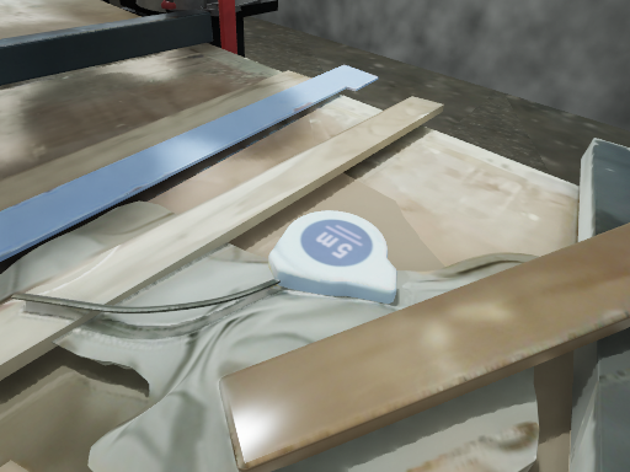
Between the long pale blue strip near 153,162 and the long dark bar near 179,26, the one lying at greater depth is the long dark bar.
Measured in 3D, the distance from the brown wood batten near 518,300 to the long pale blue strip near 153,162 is 0.250 meters.
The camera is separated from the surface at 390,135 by 0.335 meters.
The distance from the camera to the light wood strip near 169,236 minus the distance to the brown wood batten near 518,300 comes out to 0.061 meters.
